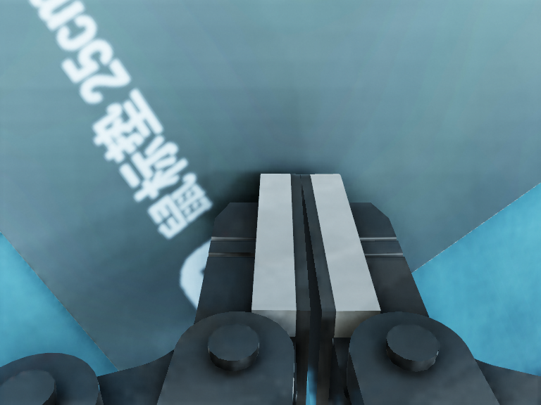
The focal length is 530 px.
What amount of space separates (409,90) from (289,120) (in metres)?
0.025

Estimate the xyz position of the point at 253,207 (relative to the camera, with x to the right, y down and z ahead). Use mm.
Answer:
(-3, 1, 87)

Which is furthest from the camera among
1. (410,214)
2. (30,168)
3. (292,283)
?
(410,214)

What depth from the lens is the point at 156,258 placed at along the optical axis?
0.096 m

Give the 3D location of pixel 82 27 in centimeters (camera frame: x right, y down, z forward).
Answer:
(-2.9, -2.7, 8.3)

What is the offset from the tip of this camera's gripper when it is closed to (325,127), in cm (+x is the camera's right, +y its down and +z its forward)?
(0.5, -2.1, 0.9)

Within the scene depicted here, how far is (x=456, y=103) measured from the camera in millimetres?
107

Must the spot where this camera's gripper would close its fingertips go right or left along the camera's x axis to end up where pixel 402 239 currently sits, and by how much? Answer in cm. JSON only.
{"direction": "right", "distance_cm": 2.3}

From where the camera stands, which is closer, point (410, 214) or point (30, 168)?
point (30, 168)

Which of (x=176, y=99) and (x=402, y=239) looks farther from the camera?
(x=402, y=239)

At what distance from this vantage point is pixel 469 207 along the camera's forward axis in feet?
0.377

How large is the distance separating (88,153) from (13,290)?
2.8 cm

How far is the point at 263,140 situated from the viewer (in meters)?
0.097

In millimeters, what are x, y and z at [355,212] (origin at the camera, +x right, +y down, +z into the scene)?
(14, 2, 85)

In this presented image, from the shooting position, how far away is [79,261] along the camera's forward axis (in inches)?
3.62

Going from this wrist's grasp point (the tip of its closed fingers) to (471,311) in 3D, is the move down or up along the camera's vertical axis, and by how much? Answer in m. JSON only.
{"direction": "down", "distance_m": 0.019}

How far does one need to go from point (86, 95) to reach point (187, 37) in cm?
1.9

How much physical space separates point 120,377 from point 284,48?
0.062 m

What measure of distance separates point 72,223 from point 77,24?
0.033 meters

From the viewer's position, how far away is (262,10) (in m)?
0.091

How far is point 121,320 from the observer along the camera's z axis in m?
0.097

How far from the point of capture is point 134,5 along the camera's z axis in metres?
0.084

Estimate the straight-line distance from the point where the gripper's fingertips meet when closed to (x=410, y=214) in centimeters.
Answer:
3.2

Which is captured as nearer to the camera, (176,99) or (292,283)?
(292,283)

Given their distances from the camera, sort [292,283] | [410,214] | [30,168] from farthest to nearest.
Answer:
[410,214]
[30,168]
[292,283]

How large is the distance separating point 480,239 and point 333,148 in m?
0.045

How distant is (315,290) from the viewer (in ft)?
0.214
